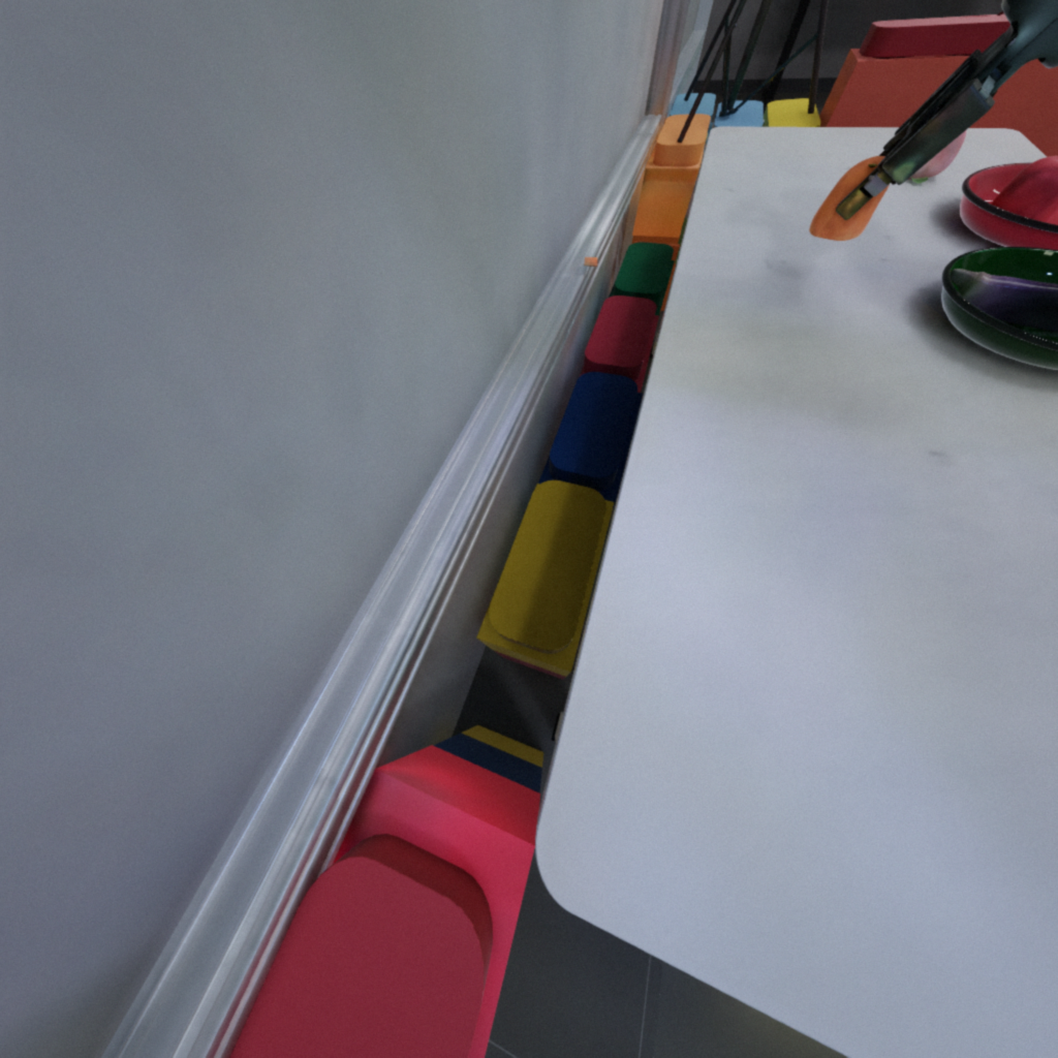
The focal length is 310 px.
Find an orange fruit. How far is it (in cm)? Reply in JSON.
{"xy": [821, 224], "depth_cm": 38.2}
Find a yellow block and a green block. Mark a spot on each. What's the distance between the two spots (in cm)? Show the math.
Yellow block: pixel (555, 557), depth ≈ 48.9 cm
Green block: pixel (652, 262), depth ≈ 88.1 cm
Gap in the image plane ≈ 84.8 cm
Depth gap = 88.1 − 48.9 = 39.2 cm
Distance = √(gap in the image plane² + depth gap²) = √(84.8² + 39.2²) = 93.4 cm
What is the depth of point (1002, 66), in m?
0.262
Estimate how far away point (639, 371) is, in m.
0.709
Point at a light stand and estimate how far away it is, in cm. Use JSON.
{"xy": [725, 112], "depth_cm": 93.9}
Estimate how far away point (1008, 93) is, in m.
0.751
